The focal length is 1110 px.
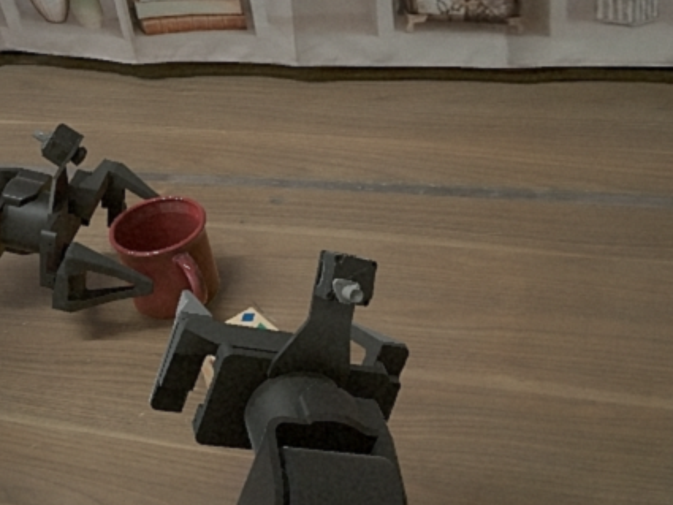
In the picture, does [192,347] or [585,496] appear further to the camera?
[585,496]

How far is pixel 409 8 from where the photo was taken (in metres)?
1.23

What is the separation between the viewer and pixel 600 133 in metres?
1.14

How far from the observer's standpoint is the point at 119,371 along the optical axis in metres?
0.95

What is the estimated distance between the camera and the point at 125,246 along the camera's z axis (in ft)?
3.30

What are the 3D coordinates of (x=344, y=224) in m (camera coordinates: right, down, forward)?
(0.008, -0.028, 1.080)

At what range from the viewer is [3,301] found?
3.465 feet

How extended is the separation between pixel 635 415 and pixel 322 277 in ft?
1.14

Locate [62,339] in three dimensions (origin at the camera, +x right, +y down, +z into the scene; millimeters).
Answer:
(-247, 78, 998)

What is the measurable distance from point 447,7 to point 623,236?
35.8 centimetres

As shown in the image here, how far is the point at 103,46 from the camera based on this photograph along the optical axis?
53.98 inches

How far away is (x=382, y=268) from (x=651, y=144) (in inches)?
12.44

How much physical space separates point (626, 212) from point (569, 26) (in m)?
0.26

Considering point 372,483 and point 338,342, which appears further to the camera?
point 338,342

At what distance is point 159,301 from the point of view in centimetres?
98.3

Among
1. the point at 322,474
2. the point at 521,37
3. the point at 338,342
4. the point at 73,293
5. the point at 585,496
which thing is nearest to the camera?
the point at 322,474

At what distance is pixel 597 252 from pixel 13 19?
0.83 m

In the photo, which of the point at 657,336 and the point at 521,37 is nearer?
the point at 657,336

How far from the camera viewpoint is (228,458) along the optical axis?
2.806 ft

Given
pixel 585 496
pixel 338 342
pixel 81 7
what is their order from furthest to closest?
pixel 81 7
pixel 585 496
pixel 338 342

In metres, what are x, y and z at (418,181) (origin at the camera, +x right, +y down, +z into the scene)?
(0.083, -0.072, 1.120)

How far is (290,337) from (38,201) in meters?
0.43

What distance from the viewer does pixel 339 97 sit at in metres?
1.28
